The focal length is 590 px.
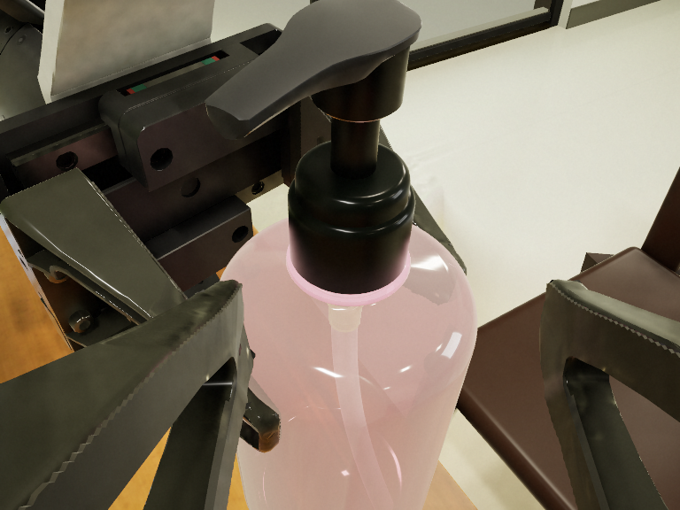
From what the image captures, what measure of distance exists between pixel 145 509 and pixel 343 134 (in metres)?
0.067

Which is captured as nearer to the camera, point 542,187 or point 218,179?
point 218,179

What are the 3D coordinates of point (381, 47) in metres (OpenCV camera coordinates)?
(0.006, -0.031, 0.088)

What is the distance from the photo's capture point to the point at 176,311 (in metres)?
0.078

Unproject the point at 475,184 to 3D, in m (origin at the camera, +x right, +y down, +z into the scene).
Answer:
(0.410, -0.212, 1.778)

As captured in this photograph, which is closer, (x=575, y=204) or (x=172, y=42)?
(x=172, y=42)

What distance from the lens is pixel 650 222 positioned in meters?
1.645

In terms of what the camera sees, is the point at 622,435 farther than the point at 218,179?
No

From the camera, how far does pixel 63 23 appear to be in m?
0.132

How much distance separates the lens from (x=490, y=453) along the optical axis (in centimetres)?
114.7

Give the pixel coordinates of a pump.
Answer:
(330,39)

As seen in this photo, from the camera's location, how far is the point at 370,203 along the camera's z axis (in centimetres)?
10.9

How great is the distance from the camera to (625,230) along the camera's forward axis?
5.320 feet

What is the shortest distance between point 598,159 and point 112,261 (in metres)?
1.967

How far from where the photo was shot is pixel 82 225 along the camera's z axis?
0.432 ft

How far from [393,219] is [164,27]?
0.091m

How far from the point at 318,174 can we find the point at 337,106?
0.060 feet

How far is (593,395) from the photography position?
8.9 cm
